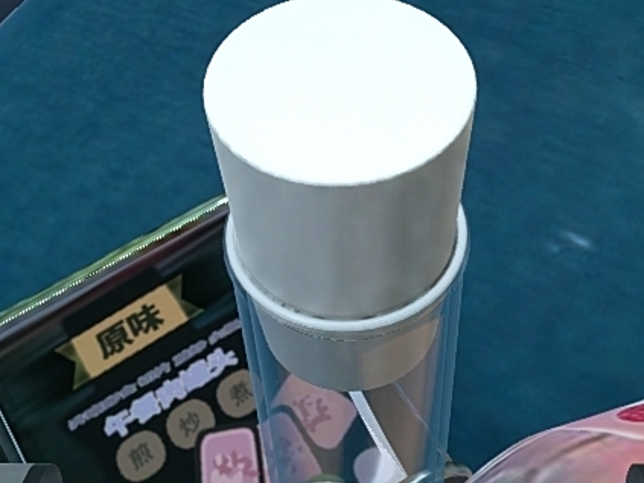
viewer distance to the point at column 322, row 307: 8.7 cm.
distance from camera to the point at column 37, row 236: 35.4 cm.
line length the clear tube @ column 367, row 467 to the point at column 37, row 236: 26.5 cm.
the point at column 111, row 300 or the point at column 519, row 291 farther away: The point at column 519, row 291.
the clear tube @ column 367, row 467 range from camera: 10.7 cm.
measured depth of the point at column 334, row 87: 8.0 cm.
